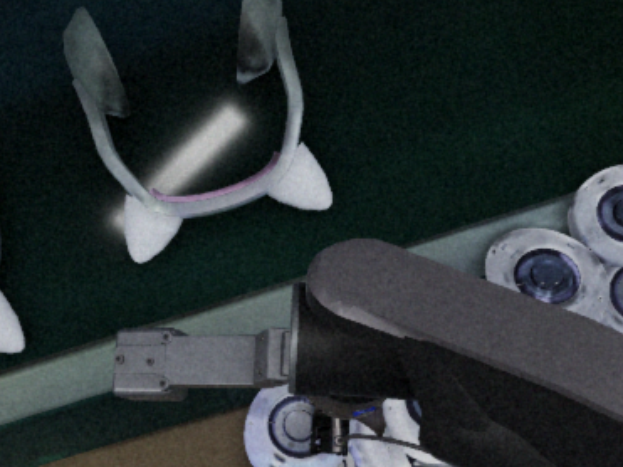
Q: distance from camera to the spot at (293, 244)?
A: 0.962 meters from the camera.
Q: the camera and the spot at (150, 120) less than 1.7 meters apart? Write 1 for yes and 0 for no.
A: 1
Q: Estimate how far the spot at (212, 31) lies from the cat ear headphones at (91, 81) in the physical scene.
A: They're about 0.134 meters apart.
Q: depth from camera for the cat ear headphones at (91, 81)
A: 0.910 meters from the camera.
